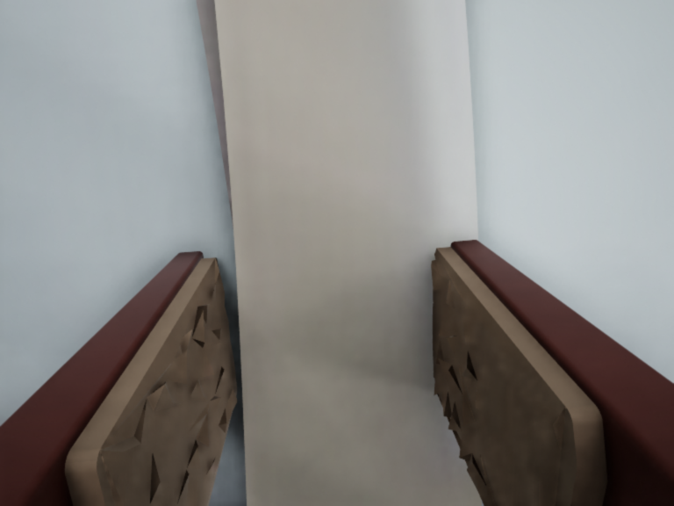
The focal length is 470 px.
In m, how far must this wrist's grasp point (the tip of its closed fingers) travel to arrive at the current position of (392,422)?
0.019

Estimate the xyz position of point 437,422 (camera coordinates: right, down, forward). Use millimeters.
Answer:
(15, 26, 71)

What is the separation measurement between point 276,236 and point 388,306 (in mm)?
18

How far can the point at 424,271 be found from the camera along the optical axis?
2.49 inches

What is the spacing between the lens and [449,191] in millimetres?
60

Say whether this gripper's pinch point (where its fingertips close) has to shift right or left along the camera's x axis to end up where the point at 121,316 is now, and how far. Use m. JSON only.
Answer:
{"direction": "left", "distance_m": 0.020}

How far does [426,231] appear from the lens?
61 mm

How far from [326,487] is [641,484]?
0.056 metres

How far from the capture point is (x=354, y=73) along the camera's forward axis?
0.055 m

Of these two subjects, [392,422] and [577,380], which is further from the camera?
[392,422]

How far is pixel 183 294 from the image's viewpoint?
0.172ft

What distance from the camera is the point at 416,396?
6.9 cm

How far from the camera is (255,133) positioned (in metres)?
0.056

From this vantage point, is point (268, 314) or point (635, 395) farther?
point (268, 314)

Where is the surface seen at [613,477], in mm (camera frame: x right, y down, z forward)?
(17, 14, 29)

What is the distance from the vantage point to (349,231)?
0.199 feet

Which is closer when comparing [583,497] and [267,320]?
[583,497]

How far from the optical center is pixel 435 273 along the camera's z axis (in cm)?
6.0

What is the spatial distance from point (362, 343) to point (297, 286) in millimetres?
13

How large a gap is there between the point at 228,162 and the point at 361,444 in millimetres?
46

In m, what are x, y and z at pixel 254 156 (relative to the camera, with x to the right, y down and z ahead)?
(-0.010, -0.012, 0.057)

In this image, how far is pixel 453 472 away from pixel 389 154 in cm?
5.2

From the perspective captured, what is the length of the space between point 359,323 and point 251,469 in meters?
0.029

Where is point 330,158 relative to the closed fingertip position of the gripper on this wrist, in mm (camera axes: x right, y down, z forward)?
(0, -21, -12)

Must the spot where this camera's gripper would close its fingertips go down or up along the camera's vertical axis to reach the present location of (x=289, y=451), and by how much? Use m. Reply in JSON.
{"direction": "down", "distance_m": 0.020}
